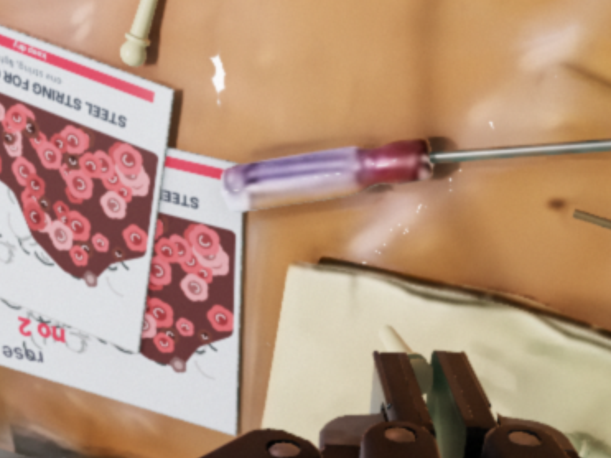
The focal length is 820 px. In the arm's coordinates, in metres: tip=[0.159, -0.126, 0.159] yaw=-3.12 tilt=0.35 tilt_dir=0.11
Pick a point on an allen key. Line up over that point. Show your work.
Allen key: at (610, 224)
Spot straight below the gripper: (462, 302)
Gap right in the image ≈ 0.035 m
Gap up in the image ≈ 0.026 m
Image right, in the arm's axes = (cos(yaw), sin(yaw)) = (cos(-3.12), sin(-3.12)) = (-1.000, -0.022)
Image up, in the arm's axes = (-sin(yaw), cos(yaw)) = (0.022, -1.000)
Move = gap right * image right + gap up * image up = 0.035 * (-1.000, -0.022) + 0.026 * (0.022, -1.000) = (-0.034, -0.027) m
Target = tip + move = (0.159, -0.126) + (-0.034, -0.027) = (0.125, -0.153) m
Distance to move = sqrt((-0.034)^2 + (-0.027)^2) = 0.043 m
Lined up before moving (within 0.02 m)? 0.043 >= 0.02, so no
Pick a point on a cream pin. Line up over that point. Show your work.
Cream pin: at (135, 35)
Spot straight below the gripper: (462, 302)
Gap right in the image ≈ -0.105 m
Gap up in the image ≈ 0.063 m
Image right, in the arm's axes = (cos(yaw), sin(yaw)) = (cos(-3.12), sin(-3.12)) = (-1.000, -0.022)
Image up, in the arm's axes = (-sin(yaw), cos(yaw)) = (0.022, -1.000)
Move = gap right * image right + gap up * image up = -0.105 * (-1.000, -0.022) + 0.063 * (0.022, -1.000) = (0.106, -0.061) m
Target = tip + move = (0.159, -0.126) + (0.106, -0.061) = (0.265, -0.187) m
Distance to move = sqrt(0.106^2 + (-0.061)^2) = 0.122 m
Lined up before moving (within 0.02 m)? 0.122 >= 0.02, so no
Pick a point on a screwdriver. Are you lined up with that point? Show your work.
Screwdriver: at (407, 165)
Spot straight below the gripper: (462, 302)
Gap right in the image ≈ -0.019 m
Gap up in the image ≈ 0.036 m
Image right, in the arm's axes = (cos(yaw), sin(yaw)) = (cos(-3.12), sin(-3.12)) = (-1.000, -0.022)
Image up, in the arm's axes = (-sin(yaw), cos(yaw)) = (0.022, -1.000)
Move = gap right * image right + gap up * image up = -0.019 * (-1.000, -0.022) + 0.036 * (0.022, -1.000) = (0.020, -0.036) m
Target = tip + move = (0.159, -0.126) + (0.020, -0.036) = (0.179, -0.162) m
Distance to move = sqrt(0.020^2 + (-0.036)^2) = 0.041 m
Lined up (within 0.02 m)? 0.041 >= 0.02, so no
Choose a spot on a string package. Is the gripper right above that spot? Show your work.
String package: at (4, 167)
Spot straight below the gripper: (462, 302)
Gap right in the image ≈ -0.156 m
Gap up in the image ≈ 0.018 m
Image right, in the arm's axes = (cos(yaw), sin(yaw)) = (cos(-3.12), sin(-3.12)) = (-1.000, -0.022)
Image up, in the arm's axes = (-sin(yaw), cos(yaw)) = (0.022, -1.000)
Move = gap right * image right + gap up * image up = -0.156 * (-1.000, -0.022) + 0.018 * (0.022, -1.000) = (0.156, -0.015) m
Target = tip + move = (0.159, -0.126) + (0.156, -0.015) = (0.315, -0.141) m
Distance to move = sqrt(0.156^2 + (-0.015)^2) = 0.157 m
Lined up (within 0.02 m)? 0.157 >= 0.02, so no
